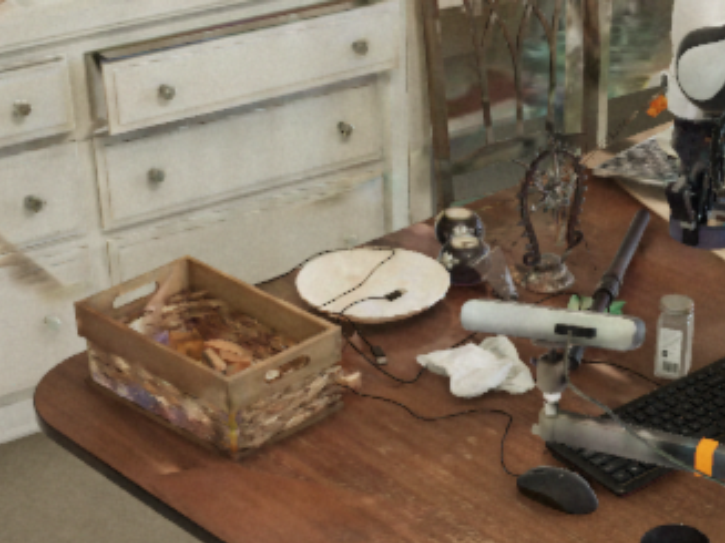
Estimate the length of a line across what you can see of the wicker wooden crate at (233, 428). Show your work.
True size ≈ 35.3 cm
Edge pixels: (84, 299), (329, 414)
Size in the image = sqrt((329 - 84)^2 + (414 - 299)^2) = 271 px
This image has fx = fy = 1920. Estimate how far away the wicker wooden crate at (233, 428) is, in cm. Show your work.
Distance = focal length * true size / size in the image = 1920 * 35.3 / 271 = 250.1 cm
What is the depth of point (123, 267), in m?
3.872
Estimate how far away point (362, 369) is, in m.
2.588
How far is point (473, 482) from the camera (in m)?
2.357
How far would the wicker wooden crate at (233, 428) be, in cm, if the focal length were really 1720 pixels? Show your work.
Distance = focal length * true size / size in the image = 1720 * 35.3 / 271 = 224.0 cm
